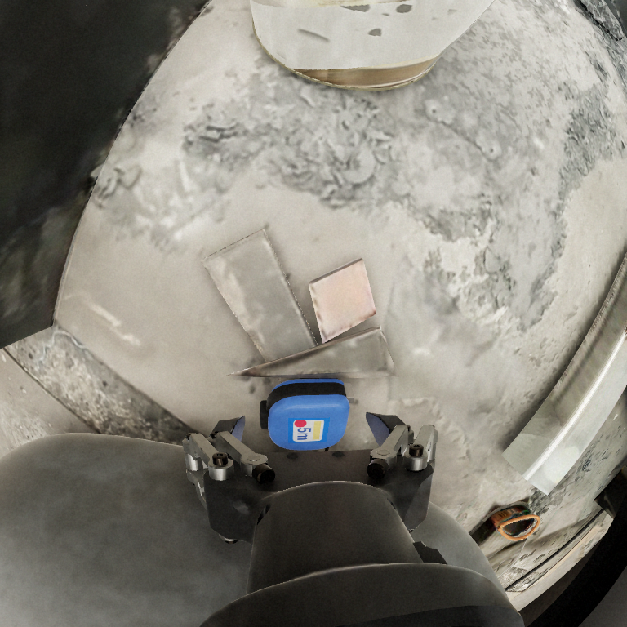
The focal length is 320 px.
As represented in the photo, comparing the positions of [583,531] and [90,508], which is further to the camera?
[583,531]

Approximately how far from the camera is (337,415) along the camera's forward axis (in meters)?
0.221

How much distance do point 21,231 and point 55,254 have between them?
0.171 ft

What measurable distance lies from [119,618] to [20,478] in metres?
0.119

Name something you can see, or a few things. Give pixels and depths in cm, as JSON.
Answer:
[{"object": "blue tape measure", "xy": [300, 423], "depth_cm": 22.2}, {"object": "long metal beam", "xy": [588, 389], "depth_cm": 22.6}, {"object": "small triangular offcut", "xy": [322, 360], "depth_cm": 22.8}, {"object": "small steel bar", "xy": [273, 317], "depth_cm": 22.9}, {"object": "pink square plate", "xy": [344, 290], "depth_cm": 23.0}]

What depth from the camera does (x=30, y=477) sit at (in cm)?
12.6

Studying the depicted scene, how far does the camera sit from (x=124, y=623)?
7.0cm

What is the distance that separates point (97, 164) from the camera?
0.194 metres

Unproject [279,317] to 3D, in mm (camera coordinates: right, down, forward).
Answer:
(-24, 3, 230)

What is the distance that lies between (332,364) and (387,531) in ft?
0.547

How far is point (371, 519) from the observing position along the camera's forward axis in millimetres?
68

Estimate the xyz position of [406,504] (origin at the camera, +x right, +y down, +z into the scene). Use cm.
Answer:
(3.4, 6.9, 9.8)

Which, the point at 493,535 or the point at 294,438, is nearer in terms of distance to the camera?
the point at 294,438

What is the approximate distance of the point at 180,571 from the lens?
0.104 metres

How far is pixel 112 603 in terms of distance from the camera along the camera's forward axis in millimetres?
75

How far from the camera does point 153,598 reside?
0.086 meters

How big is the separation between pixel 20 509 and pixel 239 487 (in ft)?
0.468

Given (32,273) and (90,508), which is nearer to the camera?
(90,508)
